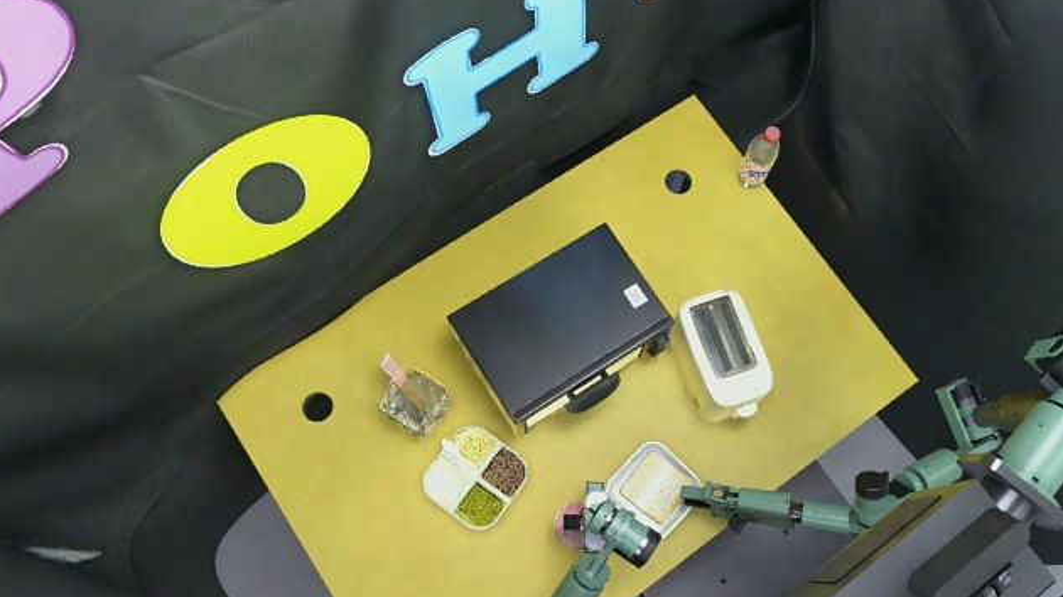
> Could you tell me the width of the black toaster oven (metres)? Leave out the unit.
0.36
